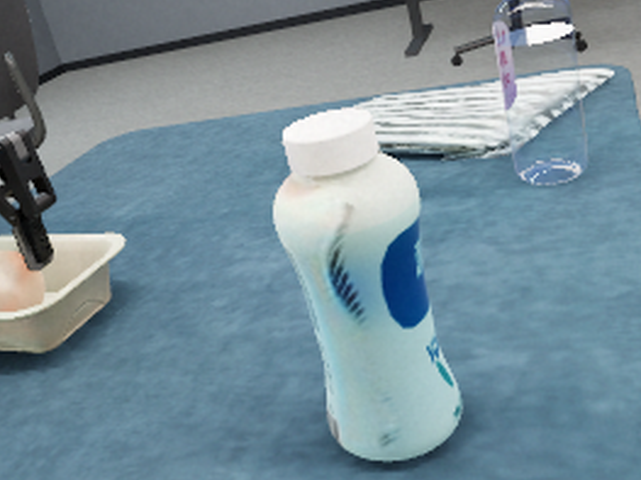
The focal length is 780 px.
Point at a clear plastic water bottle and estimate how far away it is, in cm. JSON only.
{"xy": [520, 32], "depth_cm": 57.7}
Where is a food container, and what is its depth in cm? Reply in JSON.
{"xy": [79, 257], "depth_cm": 64.1}
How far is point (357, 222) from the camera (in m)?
0.330
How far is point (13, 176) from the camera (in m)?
0.537
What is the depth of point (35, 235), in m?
0.566
